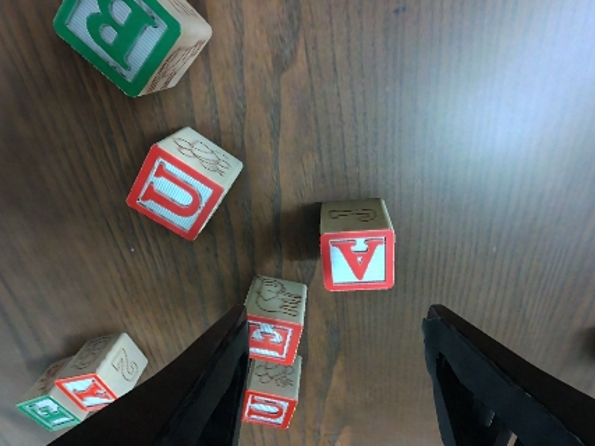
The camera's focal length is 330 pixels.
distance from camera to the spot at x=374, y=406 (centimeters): 22.8
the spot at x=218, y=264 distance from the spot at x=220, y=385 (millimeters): 119
